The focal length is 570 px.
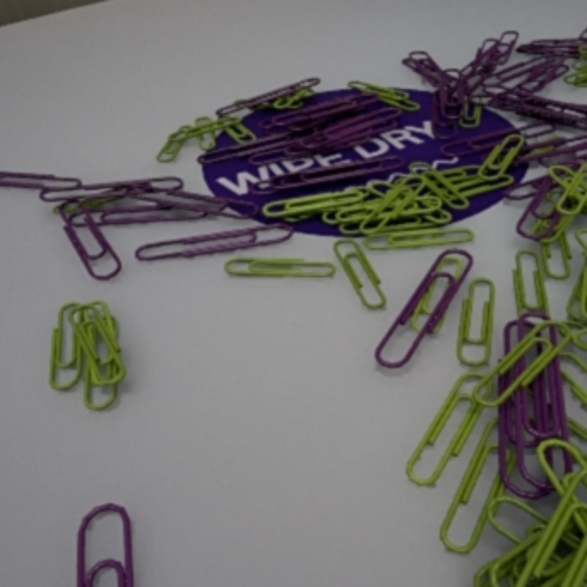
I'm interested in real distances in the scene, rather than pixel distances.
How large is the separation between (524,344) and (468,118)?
0.434ft

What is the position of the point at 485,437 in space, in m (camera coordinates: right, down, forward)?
(0.039, 0.029, 0.115)

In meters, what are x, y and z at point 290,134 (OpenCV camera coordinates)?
(-0.001, -0.063, 0.230)

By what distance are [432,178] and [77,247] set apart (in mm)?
120

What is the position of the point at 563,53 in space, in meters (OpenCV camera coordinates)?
(0.129, -0.115, 0.276)

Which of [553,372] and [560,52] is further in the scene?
[560,52]

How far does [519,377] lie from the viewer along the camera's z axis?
0.391 feet

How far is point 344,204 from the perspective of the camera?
0.598 ft

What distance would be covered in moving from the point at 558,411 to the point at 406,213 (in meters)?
0.08

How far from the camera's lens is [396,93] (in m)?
0.25

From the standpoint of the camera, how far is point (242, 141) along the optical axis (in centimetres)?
23.0

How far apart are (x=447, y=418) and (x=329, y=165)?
4.76 inches

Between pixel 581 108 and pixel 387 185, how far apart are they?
0.286 ft

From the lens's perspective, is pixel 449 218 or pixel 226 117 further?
pixel 226 117

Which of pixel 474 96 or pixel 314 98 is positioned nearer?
pixel 474 96

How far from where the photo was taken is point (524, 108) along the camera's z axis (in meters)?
0.22

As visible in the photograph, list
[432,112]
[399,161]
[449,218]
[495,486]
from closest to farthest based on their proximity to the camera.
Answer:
[495,486] → [449,218] → [399,161] → [432,112]

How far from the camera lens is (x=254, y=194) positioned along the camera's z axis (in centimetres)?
19.8

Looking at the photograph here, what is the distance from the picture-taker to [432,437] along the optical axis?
116 millimetres

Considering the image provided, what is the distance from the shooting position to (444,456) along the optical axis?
0.11 meters

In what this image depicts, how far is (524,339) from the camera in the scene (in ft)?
0.42

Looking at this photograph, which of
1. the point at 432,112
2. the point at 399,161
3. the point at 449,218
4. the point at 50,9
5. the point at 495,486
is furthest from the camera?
the point at 50,9

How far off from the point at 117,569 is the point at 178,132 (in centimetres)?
18.0
